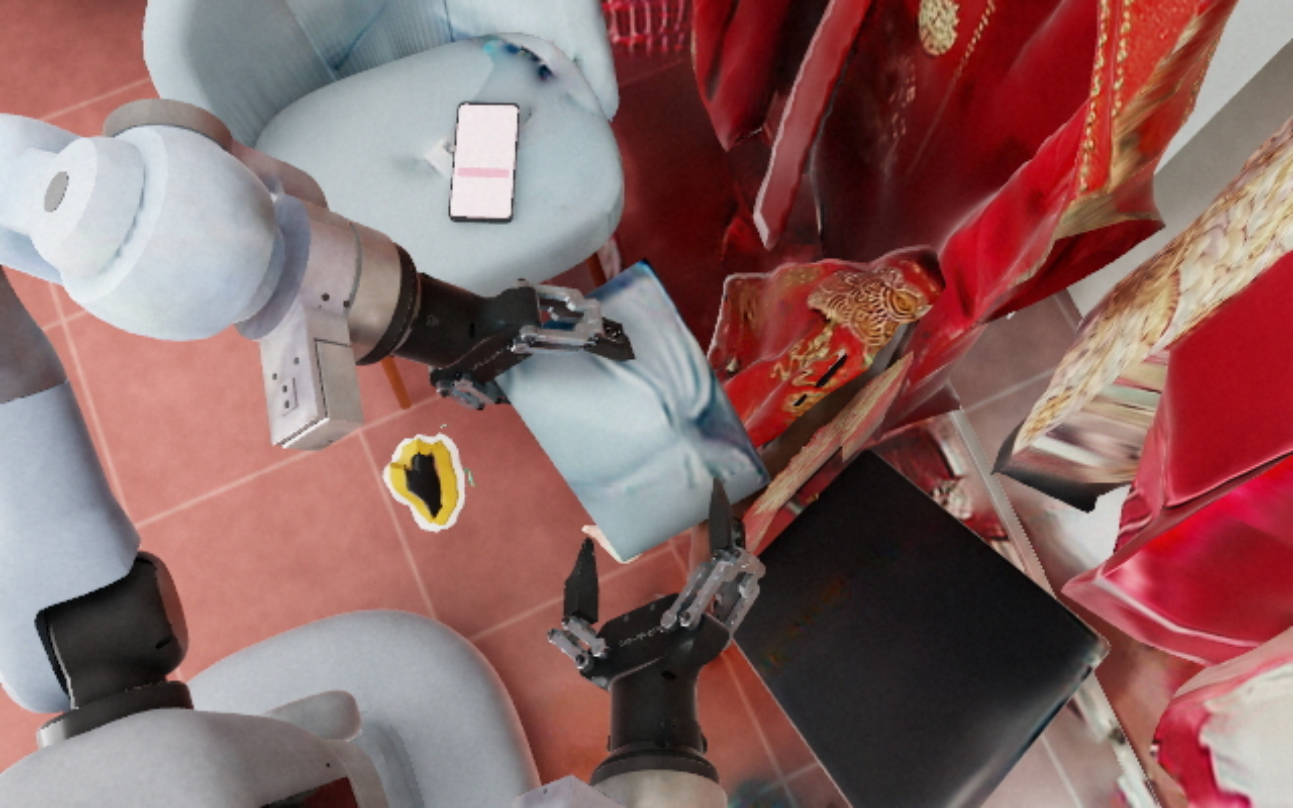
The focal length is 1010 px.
The true width of the smartphone at (473, 200) is 8.7 cm.
The direct distance between the gold patterned garment at (1122, 398) and the smartphone at (473, 200) works out to 88.7 cm.
Between the smartphone at (473, 200) and the red gold embroidered jacket at (799, 308), the nearer to the camera turns out to be the red gold embroidered jacket.
